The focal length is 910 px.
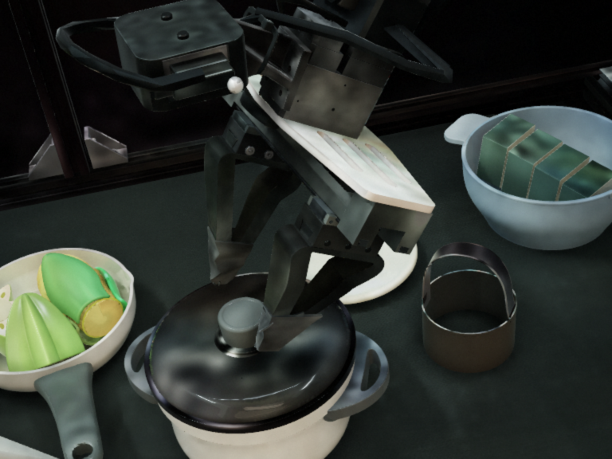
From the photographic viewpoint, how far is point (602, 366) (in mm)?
546

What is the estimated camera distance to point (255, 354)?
0.48 m

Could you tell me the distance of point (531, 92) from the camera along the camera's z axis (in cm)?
76.9

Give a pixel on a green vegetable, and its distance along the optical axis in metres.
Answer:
(68,277), 0.587 metres

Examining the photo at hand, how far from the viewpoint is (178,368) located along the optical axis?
0.48m

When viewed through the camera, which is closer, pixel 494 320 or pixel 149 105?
pixel 149 105

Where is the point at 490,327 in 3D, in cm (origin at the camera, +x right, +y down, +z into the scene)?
(11.7, 6.2, 58.0)

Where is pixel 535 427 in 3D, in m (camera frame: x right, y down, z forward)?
(0.130, 0.112, 0.516)

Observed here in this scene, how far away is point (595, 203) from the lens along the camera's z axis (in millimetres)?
589

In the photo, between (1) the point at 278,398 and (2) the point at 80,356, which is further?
(2) the point at 80,356

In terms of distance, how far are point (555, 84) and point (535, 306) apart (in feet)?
0.84

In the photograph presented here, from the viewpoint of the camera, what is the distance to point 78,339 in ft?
1.88

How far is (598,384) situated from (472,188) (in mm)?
161

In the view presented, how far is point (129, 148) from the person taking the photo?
2.494 ft

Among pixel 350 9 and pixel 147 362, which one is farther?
pixel 147 362

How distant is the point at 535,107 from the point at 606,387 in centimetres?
23.1

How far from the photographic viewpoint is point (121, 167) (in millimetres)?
735

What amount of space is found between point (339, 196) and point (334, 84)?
0.176 ft
